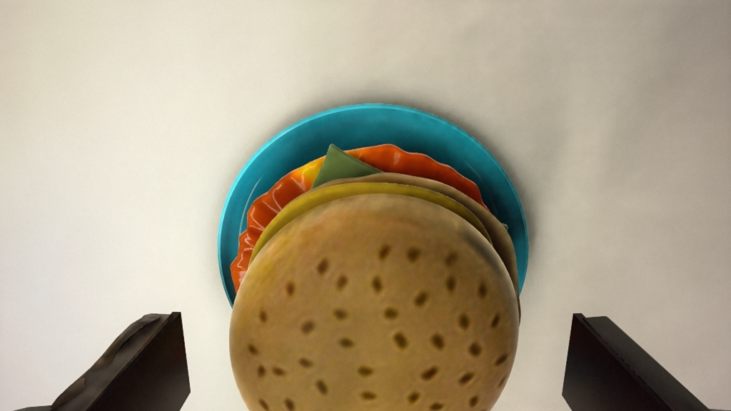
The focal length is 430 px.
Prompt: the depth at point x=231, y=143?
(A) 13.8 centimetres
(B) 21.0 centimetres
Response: A

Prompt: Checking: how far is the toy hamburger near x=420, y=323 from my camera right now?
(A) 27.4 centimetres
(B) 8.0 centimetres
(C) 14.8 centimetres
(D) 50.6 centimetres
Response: B

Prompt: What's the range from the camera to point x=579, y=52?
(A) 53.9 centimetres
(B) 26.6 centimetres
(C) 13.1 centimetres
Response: C

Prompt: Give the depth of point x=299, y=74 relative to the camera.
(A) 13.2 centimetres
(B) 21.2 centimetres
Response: A

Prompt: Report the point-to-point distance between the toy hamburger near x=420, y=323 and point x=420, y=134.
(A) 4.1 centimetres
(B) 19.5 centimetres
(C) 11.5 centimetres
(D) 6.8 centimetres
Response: D

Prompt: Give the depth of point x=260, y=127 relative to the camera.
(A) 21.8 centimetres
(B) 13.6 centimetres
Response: B

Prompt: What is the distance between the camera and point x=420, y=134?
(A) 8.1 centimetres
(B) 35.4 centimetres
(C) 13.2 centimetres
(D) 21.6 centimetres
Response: C

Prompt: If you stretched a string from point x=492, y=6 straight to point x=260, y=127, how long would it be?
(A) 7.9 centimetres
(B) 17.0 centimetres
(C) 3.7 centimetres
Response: A

